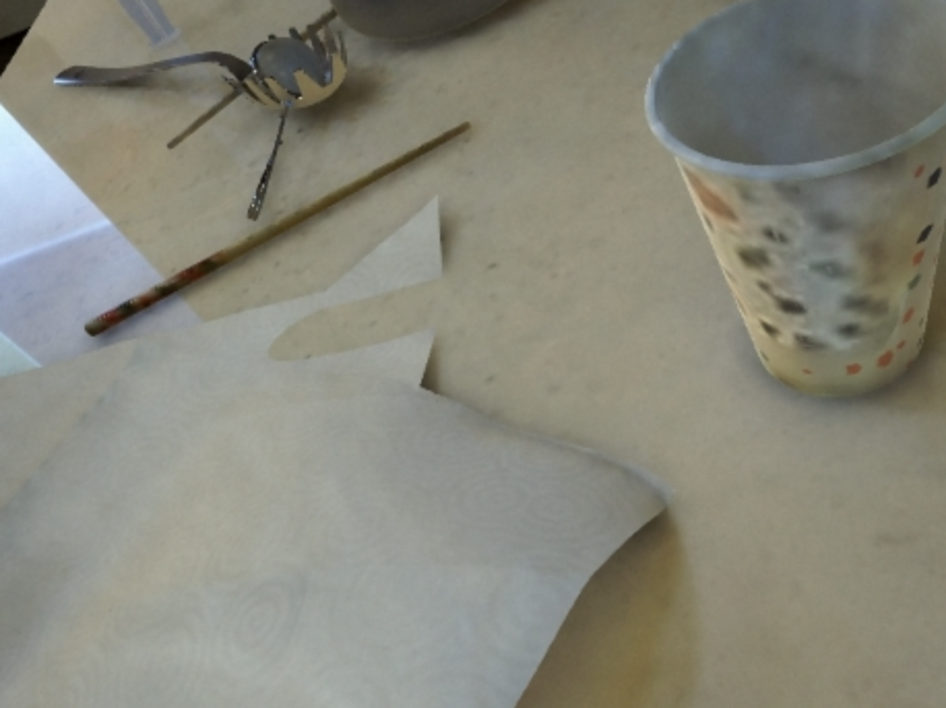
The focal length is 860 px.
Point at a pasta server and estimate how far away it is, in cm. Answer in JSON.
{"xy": [335, 73], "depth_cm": 50.8}
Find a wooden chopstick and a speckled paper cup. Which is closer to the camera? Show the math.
Wooden chopstick: at (277, 228), depth ≈ 45.6 cm
Speckled paper cup: at (812, 93), depth ≈ 28.0 cm
Compare the depths: 28.0 < 45.6
Answer: speckled paper cup
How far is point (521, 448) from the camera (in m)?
0.301
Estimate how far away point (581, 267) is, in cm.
37.4
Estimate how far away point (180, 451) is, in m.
0.364
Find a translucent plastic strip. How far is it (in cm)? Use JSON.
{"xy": [158, 27], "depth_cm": 68.4}
